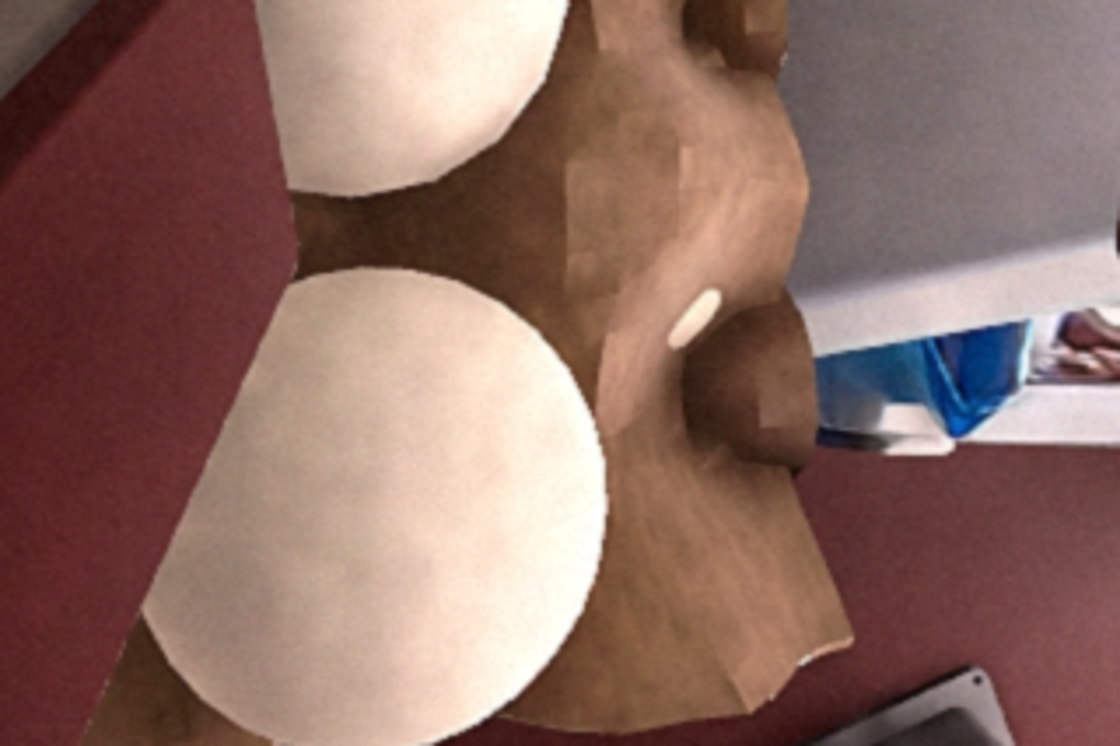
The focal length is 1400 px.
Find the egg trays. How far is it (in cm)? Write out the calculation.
Pixel: (733, 380)
Edges: (724, 322), (802, 468)
Apparent span = sqrt((802 - 724)**2 + (468 - 322)**2) = 166 px
Physical span ~ 2.1 cm
Distance from the camera = focal length * physical span / apparent span = 1400 * 2.1 / 166 = 17.7 cm
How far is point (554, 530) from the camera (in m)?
0.113
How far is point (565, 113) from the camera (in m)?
0.134
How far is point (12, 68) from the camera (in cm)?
5.5
